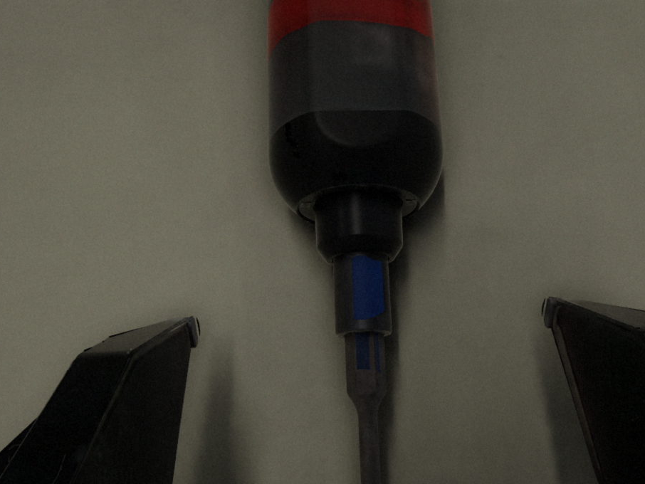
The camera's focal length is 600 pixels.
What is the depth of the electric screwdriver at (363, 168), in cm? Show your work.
Physical size ~ 3.2 cm
Edges: (269, 169), (442, 168)
Apparent size = sqrt((442 - 269)**2 + (169 - 168)**2) = 173 px
Distance = focal length * physical size / apparent size = 600 * 3.2 / 173 = 11.1 cm
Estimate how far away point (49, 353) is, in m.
0.122
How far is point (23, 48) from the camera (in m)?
0.138
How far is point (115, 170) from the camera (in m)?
0.132
